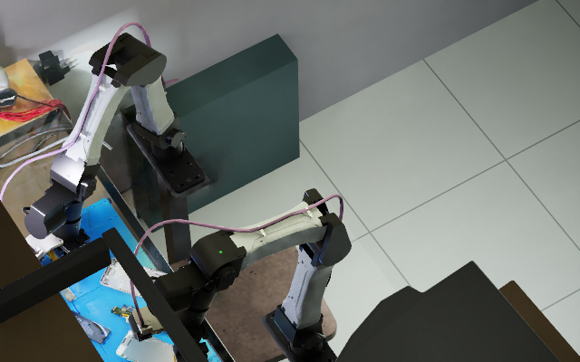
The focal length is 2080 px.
The spot at pixel x=285, y=22 has a depth from the camera of 4.9 metres.
The spot at pixel x=256, y=322 is at a depth of 4.3 metres.
Relative to the camera, the spot at pixel x=111, y=319 is deeper than the spot at pixel x=95, y=264 by 0.9 metres.
The depth of the spot at pixel x=527, y=353 is 2.7 metres.
The camera sees the spot at pixel x=550, y=270 at a depth of 5.0 metres.
The 3D distance between the spot at pixel x=111, y=319 and the spot at pixel x=95, y=264 comes to 0.9 metres.
